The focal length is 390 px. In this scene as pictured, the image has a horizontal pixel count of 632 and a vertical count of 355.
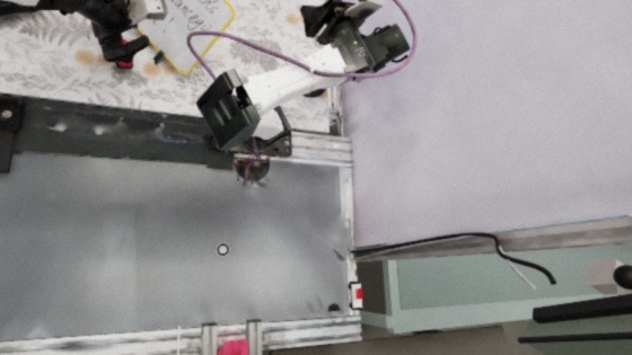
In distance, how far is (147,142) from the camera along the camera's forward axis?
0.917 metres

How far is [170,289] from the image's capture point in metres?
0.870

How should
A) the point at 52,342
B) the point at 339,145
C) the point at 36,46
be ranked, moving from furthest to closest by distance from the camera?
the point at 339,145, the point at 36,46, the point at 52,342

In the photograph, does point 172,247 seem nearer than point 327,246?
Yes

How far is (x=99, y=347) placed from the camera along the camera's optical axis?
794 mm

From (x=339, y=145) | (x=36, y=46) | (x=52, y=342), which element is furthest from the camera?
(x=339, y=145)

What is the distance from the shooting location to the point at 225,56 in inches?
41.28

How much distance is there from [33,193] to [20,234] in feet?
0.286

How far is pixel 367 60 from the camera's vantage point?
0.675m

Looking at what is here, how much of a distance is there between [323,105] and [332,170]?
0.195 m

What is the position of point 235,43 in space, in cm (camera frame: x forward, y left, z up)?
(107.0, 22.2, 36.9)

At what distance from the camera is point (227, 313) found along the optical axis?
0.908 metres

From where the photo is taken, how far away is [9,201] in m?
0.782

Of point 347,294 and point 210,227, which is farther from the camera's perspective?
point 347,294

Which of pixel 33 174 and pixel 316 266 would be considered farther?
pixel 316 266

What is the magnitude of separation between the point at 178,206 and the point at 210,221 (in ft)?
0.267

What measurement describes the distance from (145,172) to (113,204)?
97mm

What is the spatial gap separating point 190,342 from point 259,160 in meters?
0.464

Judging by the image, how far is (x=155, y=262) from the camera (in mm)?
869

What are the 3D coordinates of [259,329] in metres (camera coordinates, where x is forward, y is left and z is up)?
(0.902, 0.131, -0.348)

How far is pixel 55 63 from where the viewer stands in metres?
0.871

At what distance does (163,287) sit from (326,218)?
0.441 metres

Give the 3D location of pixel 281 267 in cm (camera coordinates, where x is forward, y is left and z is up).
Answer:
(98.6, 8.7, -22.6)
